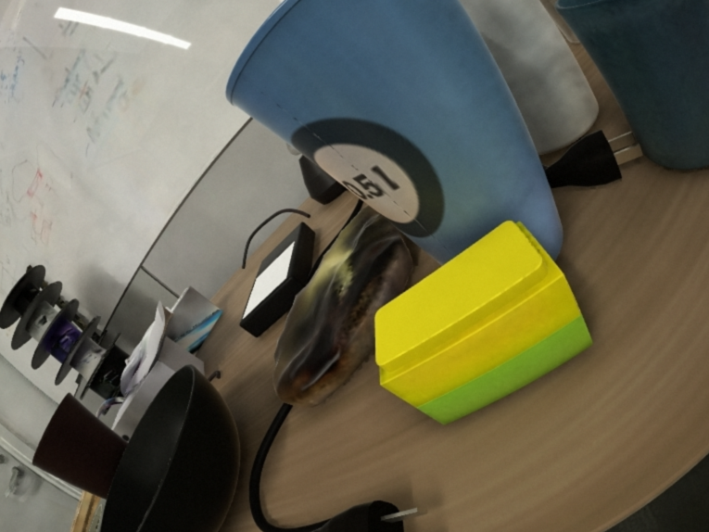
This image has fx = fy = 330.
How far apart, point to point, are the black rectangular box seen at 268,297 and pixel 685,127?
32.3 cm.
What distance is the black rectangular box seen at 268,297 from the camera at?
30.4 cm.
need distance the dark cup seen at 60,446 to the filament spool seen at 57,346
52.7 cm.
How far is pixel 446,134 located from the black bowl seen at 183,449?
18.3 cm.
dist pixel 29,320 to pixel 159,133?
51.1 cm.
